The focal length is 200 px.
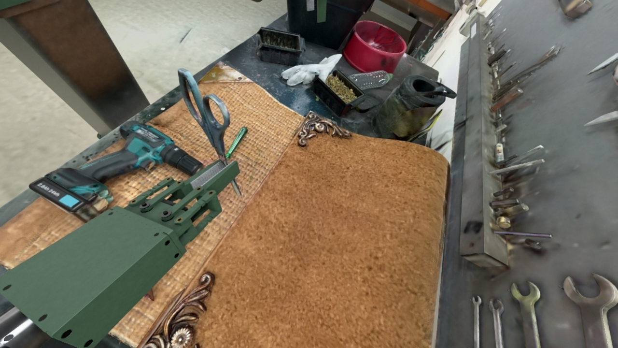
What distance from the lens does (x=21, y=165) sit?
4.187 ft

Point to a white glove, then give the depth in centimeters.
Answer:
[293,73], 72.1 centimeters

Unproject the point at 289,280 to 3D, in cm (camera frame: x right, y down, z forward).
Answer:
(-3.7, 20.1, 37.6)

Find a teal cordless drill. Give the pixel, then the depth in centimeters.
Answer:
(139, 142), 42.4 centimeters

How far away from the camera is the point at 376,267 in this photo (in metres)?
0.36

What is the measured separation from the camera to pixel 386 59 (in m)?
0.82

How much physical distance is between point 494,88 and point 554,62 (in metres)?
0.14

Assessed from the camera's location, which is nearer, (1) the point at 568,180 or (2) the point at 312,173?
(1) the point at 568,180

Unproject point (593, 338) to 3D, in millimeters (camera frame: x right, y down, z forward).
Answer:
(287, 166, 200)

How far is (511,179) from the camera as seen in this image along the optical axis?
0.38 meters

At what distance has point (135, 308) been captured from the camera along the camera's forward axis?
347 mm

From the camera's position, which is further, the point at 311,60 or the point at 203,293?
the point at 311,60

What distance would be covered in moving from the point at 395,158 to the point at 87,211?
63.4cm

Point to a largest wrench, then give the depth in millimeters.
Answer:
(597, 339), 197 millimeters

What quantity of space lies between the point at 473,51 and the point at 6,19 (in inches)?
45.75

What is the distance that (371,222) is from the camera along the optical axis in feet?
1.35

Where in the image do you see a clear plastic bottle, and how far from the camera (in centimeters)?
[368,78], 76.6 centimeters

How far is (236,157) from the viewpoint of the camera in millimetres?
521

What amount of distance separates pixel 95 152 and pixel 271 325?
1.809 feet

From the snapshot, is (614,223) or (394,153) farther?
(394,153)

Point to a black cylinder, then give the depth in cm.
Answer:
(405, 104), 58.5 cm

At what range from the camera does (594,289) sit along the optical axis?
222 millimetres
